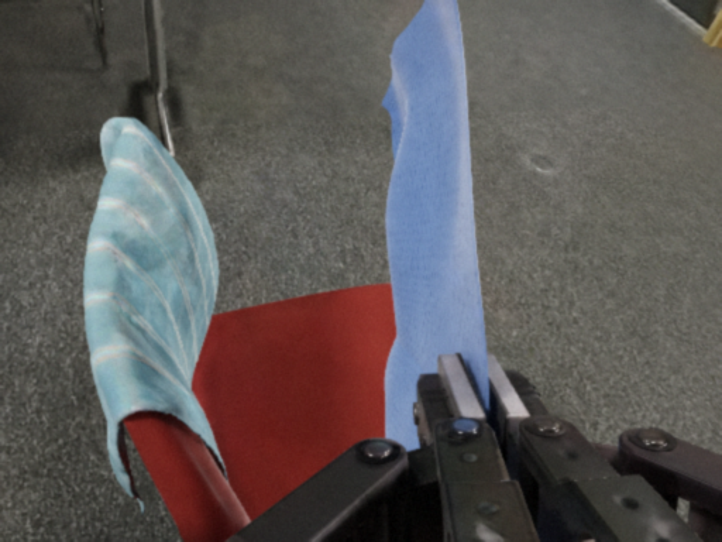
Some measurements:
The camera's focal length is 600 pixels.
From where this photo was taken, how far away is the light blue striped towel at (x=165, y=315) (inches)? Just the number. 23.9
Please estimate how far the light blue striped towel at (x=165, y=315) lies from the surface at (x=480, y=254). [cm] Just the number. 127.8
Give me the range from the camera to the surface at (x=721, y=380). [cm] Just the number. 159.2
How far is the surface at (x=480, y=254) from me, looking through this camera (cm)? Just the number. 176.0
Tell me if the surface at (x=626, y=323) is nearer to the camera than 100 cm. No.
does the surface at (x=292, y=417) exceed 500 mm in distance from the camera Yes.
